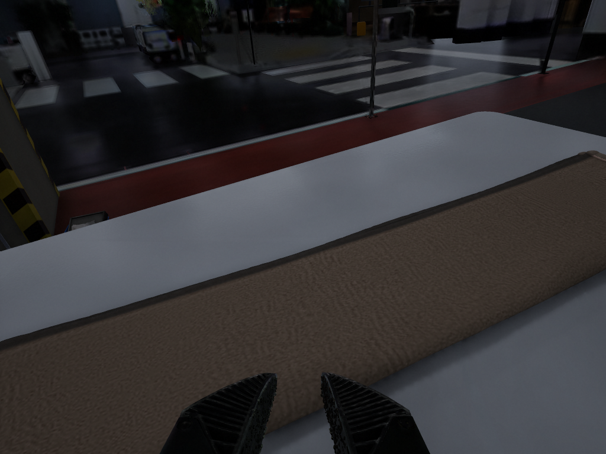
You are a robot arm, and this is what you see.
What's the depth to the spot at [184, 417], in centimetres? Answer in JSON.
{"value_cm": 12.6}

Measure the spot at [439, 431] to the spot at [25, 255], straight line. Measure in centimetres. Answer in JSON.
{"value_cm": 47.1}

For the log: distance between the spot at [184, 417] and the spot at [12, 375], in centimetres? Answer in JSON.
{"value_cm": 22.6}

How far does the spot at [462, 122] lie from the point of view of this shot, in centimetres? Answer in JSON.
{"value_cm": 71.8}

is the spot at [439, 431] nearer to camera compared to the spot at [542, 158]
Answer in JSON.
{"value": true}

